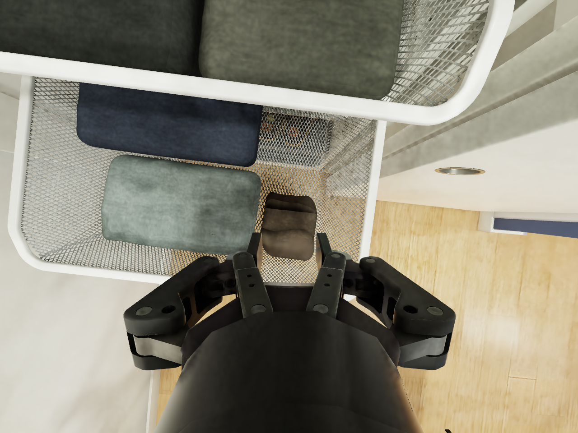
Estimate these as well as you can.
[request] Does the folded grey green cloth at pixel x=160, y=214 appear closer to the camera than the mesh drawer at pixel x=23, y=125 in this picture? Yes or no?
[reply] no
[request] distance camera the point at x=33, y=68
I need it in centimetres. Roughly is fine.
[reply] 18 centimetres
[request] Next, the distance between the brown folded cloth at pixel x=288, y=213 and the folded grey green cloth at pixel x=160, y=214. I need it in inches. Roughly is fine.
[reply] 8 inches
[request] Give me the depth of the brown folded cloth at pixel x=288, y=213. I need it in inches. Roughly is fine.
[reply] 18 inches
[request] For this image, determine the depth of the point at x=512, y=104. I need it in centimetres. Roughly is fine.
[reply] 25 centimetres
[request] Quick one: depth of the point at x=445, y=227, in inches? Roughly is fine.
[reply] 53 inches
